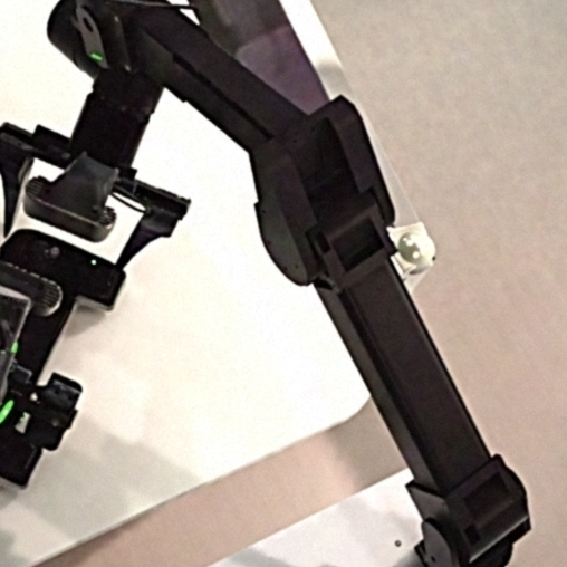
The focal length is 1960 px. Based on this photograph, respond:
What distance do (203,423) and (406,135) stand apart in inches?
38.51

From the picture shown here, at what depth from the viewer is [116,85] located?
158.0 cm

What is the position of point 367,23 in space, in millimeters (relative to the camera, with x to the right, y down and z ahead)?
(113, -347, 2650)

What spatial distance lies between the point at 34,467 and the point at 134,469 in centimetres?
9.6

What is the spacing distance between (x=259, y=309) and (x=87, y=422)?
7.37 inches

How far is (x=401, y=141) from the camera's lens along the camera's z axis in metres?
2.602

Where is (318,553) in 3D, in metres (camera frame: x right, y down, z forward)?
(0.029, 0.224, 1.623)

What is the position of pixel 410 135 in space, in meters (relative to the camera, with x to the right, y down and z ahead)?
(0.167, -0.195, 2.606)

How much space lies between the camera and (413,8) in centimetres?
267.0

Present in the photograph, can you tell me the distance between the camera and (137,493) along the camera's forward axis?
1679mm

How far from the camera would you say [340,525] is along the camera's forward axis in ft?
5.360

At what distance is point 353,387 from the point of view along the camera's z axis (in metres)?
1.745

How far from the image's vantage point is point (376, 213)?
1.439 m

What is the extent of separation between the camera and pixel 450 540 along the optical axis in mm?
1509

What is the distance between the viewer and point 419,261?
2.016 m

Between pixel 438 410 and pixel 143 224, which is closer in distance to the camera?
pixel 438 410

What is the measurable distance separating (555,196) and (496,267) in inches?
5.26

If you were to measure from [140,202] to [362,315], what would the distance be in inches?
9.60

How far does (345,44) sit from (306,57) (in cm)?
56.9
